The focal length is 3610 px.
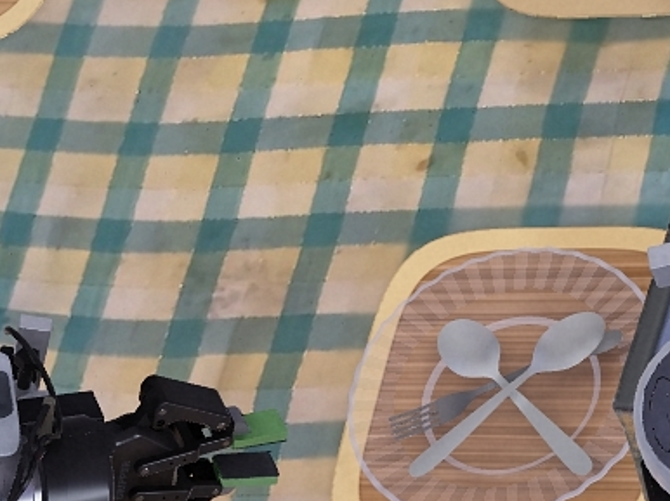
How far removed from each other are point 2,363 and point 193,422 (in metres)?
0.130

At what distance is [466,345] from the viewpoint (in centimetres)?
250.4

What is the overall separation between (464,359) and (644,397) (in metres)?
0.931

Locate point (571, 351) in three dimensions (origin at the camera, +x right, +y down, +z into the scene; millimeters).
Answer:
(162, 69, 2466)

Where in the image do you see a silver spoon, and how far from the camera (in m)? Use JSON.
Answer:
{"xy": [457, 344], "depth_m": 2.507}

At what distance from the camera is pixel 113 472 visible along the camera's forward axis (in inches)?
91.17

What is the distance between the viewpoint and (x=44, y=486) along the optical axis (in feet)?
7.473

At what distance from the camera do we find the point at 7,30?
2.886 metres

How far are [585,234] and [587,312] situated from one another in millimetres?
94

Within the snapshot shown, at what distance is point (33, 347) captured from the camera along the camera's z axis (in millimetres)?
2364

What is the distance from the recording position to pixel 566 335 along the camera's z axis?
247.5cm

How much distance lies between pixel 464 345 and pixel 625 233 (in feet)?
0.475

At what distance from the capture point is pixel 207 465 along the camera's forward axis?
7.802 ft

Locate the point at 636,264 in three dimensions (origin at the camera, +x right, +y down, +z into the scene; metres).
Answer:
(0.211, 0.010, 2.524)

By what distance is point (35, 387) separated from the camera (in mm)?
2359
